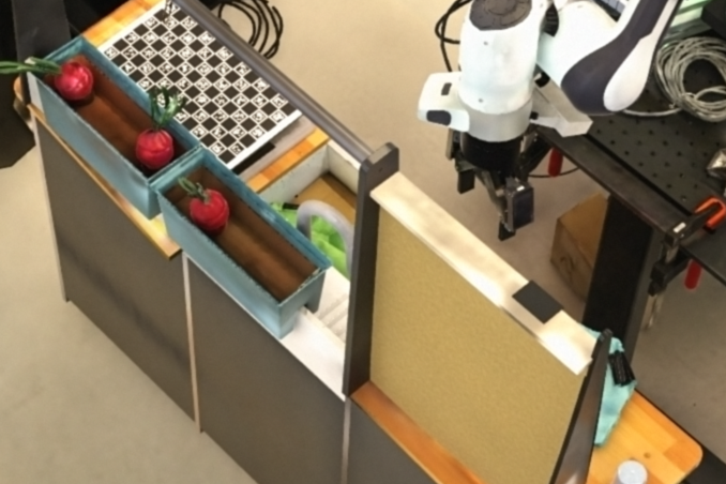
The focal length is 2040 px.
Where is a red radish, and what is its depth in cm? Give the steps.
Position in the image: (159, 152)
Edge pixels: (148, 166), (168, 93)
Span in pixels = √((168 − 148)² + (166 − 93)²) = 76 px
Physical span ≈ 10.6 cm
Depth = focal length × physical span ÷ span in pixels = 2040 × 10.6 ÷ 76 = 284.5 cm
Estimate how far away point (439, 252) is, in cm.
231.9
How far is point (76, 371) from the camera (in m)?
3.430
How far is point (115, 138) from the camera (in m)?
2.862
